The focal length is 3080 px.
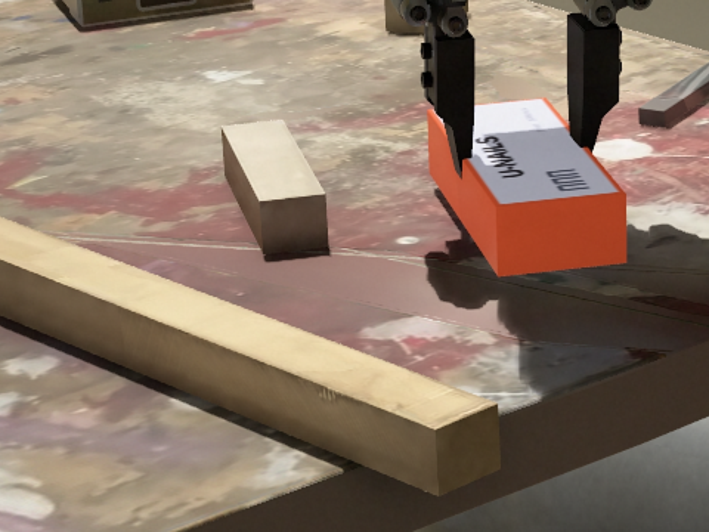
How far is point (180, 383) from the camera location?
3.029 ft

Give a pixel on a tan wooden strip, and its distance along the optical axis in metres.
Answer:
(24, 268), 0.972 metres

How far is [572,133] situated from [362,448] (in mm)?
211

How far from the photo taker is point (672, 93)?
1149 millimetres

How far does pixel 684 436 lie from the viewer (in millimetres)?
1375

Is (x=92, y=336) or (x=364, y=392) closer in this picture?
(x=364, y=392)

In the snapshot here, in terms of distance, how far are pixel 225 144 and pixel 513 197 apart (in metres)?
0.145

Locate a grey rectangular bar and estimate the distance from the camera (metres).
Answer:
[677,102], 1.139 metres

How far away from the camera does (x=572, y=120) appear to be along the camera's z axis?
103.7 centimetres

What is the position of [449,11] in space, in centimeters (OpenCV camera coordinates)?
(3.1, -8.3, 100.0)

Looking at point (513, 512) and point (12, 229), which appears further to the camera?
point (513, 512)

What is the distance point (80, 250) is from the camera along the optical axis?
984 millimetres

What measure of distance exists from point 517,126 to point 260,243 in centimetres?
9.8

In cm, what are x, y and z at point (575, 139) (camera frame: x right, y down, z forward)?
(7.4, -4.2, 103.6)

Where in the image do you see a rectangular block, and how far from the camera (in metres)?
(281, 189), 1.033 metres

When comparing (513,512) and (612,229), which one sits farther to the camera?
(513,512)

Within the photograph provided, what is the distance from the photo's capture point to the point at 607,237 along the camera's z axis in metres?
0.991

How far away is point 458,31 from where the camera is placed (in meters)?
1.000

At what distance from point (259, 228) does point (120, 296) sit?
98 millimetres

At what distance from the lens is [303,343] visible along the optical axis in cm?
90.0
